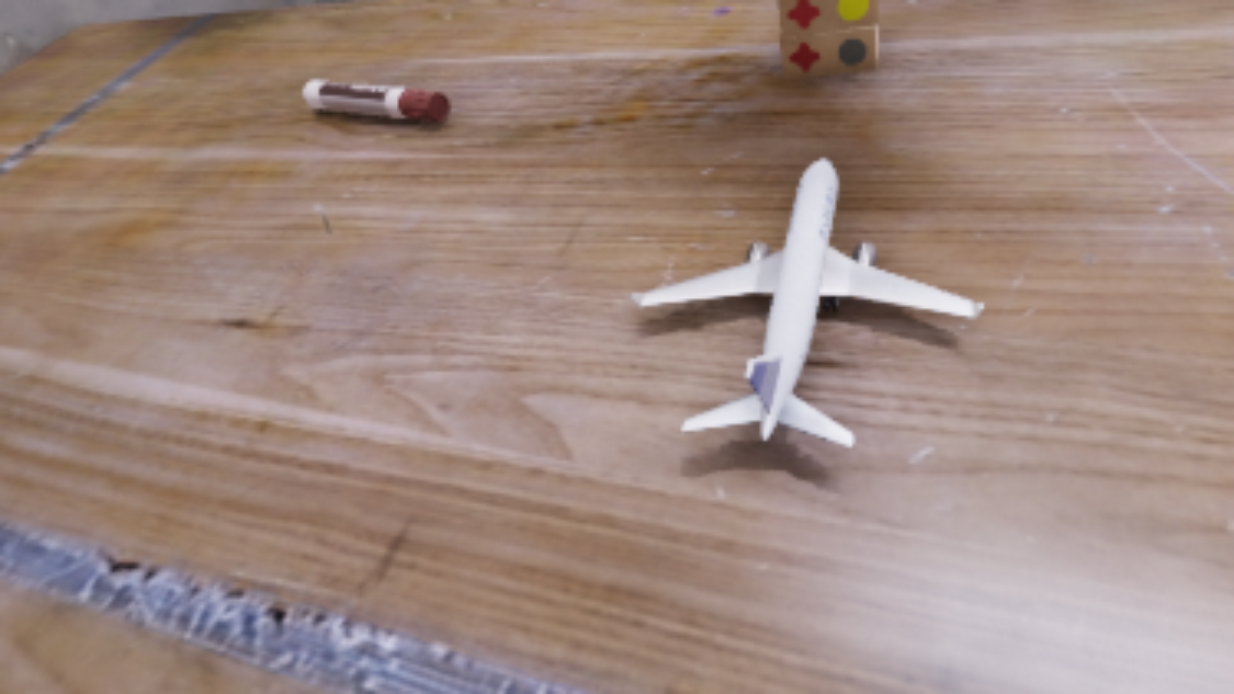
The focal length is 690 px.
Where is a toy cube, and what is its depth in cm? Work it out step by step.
Position in the image: (837, 41)
Edges: (780, 9), (877, 3)
Size in the image = √((877 - 780)² + (9 - 3)²) = 97 px
Physical size ≈ 4.8 cm
Depth = focal length × physical size / size in the image = 690 × 4.8 / 97 = 34.1 cm
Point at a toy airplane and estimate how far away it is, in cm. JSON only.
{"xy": [791, 271], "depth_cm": 25.4}
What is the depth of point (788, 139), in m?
0.346
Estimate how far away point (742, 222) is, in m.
0.313
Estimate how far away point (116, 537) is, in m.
0.273
